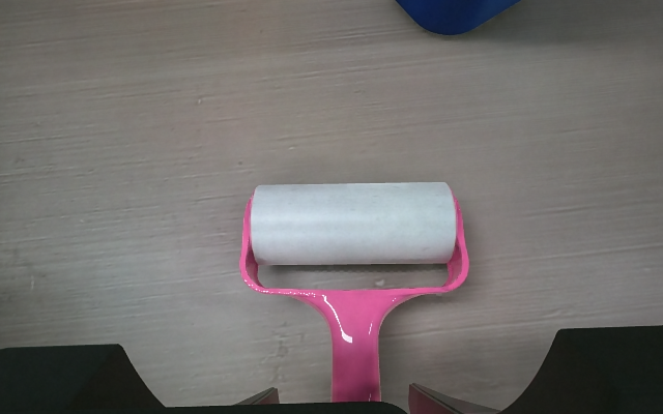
Operator: Depth estimate for the spot at pixel [519, 150], please.
Robot: 9.0 inches.
Operator: Depth estimate for the white cylindrical roll located at [355, 225], please.
Robot: 6.9 inches.
Operator: Depth estimate for the pink lint roller handle located at [356, 339], please.
Robot: 6.2 inches.
Operator: Depth estimate for the spot at pixel [350, 146], please.
Robot: 9.2 inches.
Operator: Depth estimate for the spot at pixel [527, 390], please.
Robot: 2.4 inches.
Operator: Depth estimate for the spot at pixel [528, 179], please.
Robot: 8.8 inches.
